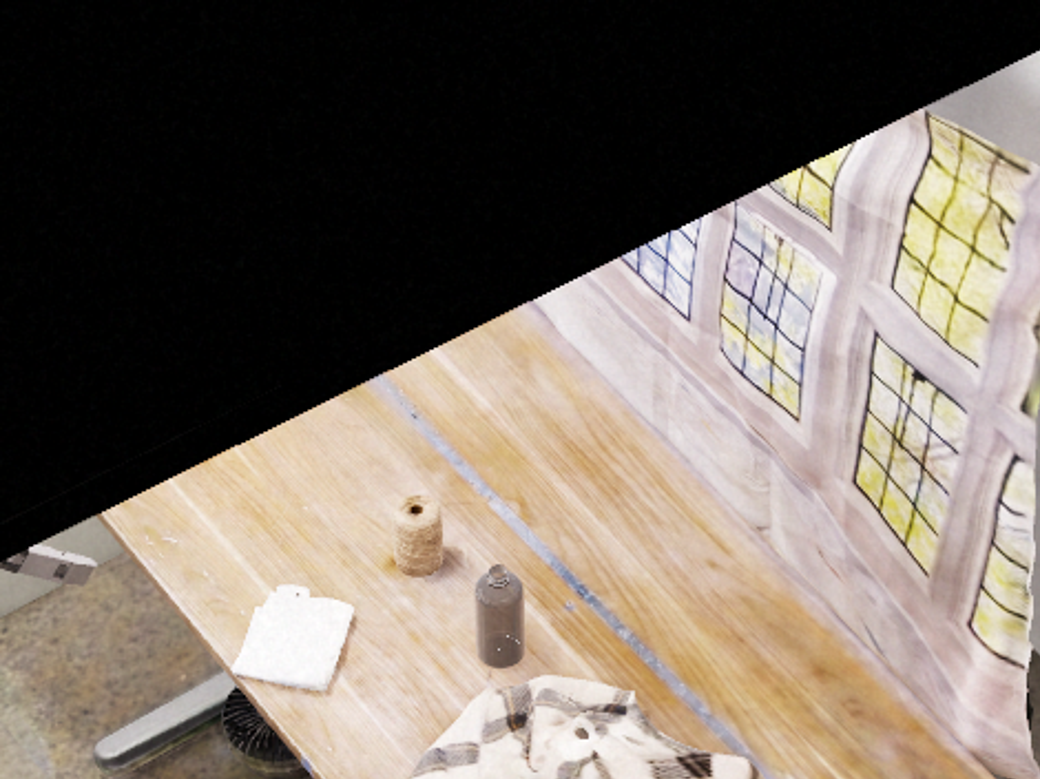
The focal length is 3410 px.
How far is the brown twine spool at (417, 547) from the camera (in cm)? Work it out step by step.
Actual size ≈ 12.0 cm
Edge pixels: (414, 493), (420, 577)
Size in pixels = √((420 - 414)² + (577 - 493)²) = 84 px
Depth = focal length · actual size / size in pixels = 3410 · 12.0 / 84 = 487.1 cm
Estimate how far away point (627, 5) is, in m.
3.092
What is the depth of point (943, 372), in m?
4.253
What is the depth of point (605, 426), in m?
4.960
